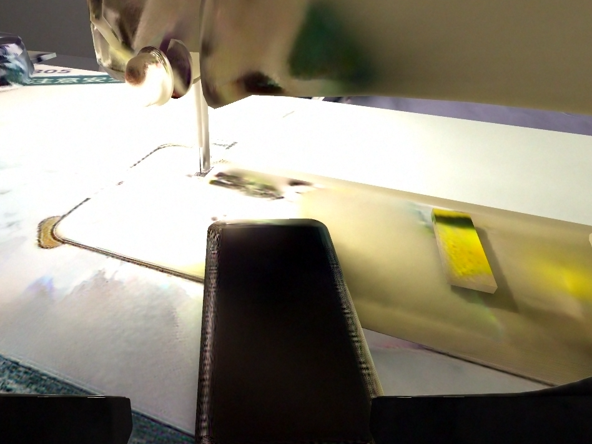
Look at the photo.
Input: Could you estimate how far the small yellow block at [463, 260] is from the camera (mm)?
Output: about 240 millimetres
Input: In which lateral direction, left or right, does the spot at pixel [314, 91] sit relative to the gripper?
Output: right
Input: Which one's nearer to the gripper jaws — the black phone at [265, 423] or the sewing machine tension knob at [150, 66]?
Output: the black phone
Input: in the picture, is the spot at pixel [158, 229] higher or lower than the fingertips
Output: higher
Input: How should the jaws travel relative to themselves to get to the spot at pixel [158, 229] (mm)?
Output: left by 70 millimetres, up by 8 millimetres, forward by 174 millimetres
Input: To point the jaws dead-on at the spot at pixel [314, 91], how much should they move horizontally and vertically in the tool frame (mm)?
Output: right by 35 millimetres, up by 104 millimetres
